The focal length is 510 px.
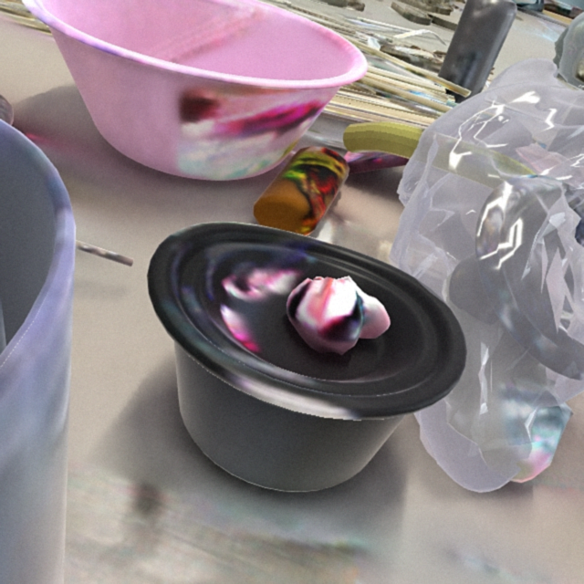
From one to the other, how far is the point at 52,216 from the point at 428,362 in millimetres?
145

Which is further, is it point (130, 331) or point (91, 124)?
point (91, 124)

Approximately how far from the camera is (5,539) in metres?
0.06

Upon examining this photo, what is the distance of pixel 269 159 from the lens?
1.240 ft

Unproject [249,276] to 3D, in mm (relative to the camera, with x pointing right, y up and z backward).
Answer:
(-18, 7, -213)

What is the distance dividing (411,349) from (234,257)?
79 millimetres

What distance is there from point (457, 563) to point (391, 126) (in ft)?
0.80

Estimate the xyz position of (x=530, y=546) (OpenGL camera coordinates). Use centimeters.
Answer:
(9.8, -10.4, -20.9)

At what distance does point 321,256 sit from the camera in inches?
9.35

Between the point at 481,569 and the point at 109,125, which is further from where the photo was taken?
the point at 109,125

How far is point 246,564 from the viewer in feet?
0.59

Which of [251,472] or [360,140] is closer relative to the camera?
[251,472]

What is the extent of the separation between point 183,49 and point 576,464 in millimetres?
443

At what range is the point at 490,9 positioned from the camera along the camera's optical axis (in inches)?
23.98

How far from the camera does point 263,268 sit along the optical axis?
0.22 m

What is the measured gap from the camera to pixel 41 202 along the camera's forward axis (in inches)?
3.13

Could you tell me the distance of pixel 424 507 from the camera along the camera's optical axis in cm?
21.1
